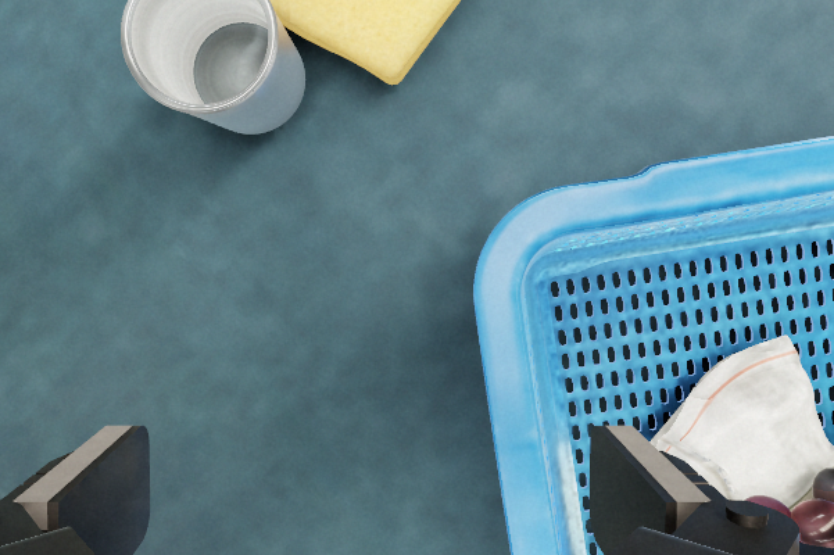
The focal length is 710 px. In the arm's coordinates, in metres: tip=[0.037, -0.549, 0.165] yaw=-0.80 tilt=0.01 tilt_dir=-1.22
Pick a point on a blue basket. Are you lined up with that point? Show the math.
Blue basket: pixel (707, 193)
Spot straight below the gripper: (377, 303)
Offset right in the image: about 0.112 m
Offset up in the image: about 0.054 m
Image right, in the arm's axes = (cos(yaw), sin(yaw)) = (cos(-0.80), sin(-0.80)) = (0.697, -0.717)
Image up, in the arm's axes = (-sin(yaw), cos(yaw)) = (0.717, 0.697)
Move = offset right * image right + offset up * image up = 0.112 * (0.697, -0.717) + 0.054 * (0.717, 0.697) = (0.117, -0.043) m
Target = tip + move = (0.037, -0.549) + (0.117, -0.043) = (0.154, -0.592) m
Distance to move = sqrt(0.117^2 + (-0.043)^2) = 0.125 m
Lined up (within 0.02 m)? 0.125 >= 0.02, so no
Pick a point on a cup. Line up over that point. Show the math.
Cup: pixel (233, 70)
Spot straight below the gripper: (377, 303)
Offset right in the image: about -0.066 m
Offset up in the image: about 0.110 m
Image right, in the arm's axes = (cos(yaw), sin(yaw)) = (cos(-0.80), sin(-0.80)) = (0.697, -0.717)
Image up, in the arm's axes = (-sin(yaw), cos(yaw)) = (0.717, 0.697)
Move = offset right * image right + offset up * image up = -0.066 * (0.697, -0.717) + 0.110 * (0.717, 0.697) = (0.033, 0.124) m
Target = tip + move = (0.037, -0.549) + (0.033, 0.124) = (0.070, -0.425) m
Distance to move = sqrt(0.033^2 + 0.124^2) = 0.128 m
Already lined up (within 0.02 m)? 0.128 >= 0.02, so no
